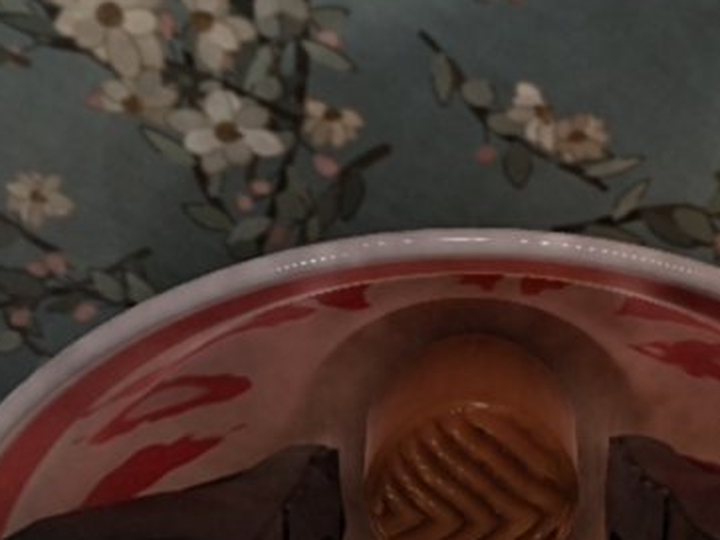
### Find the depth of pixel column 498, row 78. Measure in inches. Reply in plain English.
Seen from the camera, pixel column 498, row 78 lies at a depth of 7.5 inches.

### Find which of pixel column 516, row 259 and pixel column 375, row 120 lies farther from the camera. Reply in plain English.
Given pixel column 516, row 259 and pixel column 375, row 120, the farther one from the lens is pixel column 375, row 120.

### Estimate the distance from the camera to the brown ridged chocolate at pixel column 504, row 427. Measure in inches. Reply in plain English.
The camera's distance to the brown ridged chocolate at pixel column 504, row 427 comes out to 7.5 inches.

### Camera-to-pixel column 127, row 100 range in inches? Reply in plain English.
From the viewpoint of this photo, pixel column 127, row 100 is 7.6 inches away.

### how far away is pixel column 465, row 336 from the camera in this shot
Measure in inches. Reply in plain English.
The camera sees pixel column 465, row 336 at a depth of 8.0 inches.

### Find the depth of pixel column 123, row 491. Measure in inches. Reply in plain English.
Pixel column 123, row 491 lies at roughly 7.4 inches from the camera.

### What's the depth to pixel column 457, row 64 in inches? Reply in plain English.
The camera's distance to pixel column 457, row 64 comes out to 7.4 inches.

